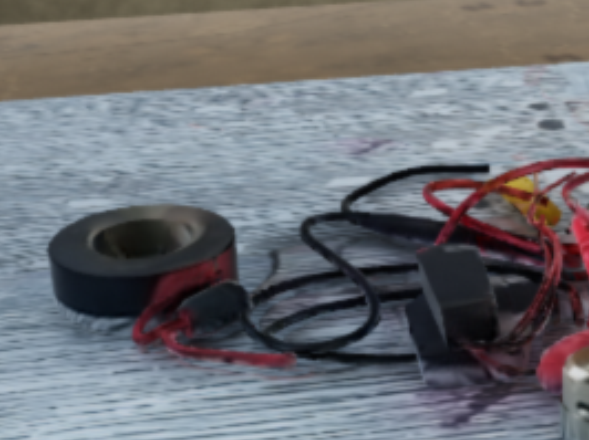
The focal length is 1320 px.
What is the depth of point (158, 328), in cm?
39.6
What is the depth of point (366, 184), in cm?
50.6
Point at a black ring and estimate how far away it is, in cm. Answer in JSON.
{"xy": [102, 279], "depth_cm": 40.3}
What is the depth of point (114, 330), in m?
0.410
